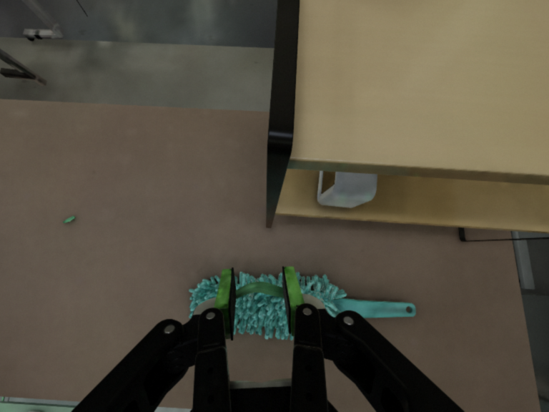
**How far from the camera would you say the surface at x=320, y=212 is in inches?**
11.4 inches.

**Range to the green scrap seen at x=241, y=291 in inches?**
5.9 inches.

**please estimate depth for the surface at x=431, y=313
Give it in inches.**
17.0 inches.

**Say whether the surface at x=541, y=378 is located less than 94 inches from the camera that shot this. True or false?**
True.

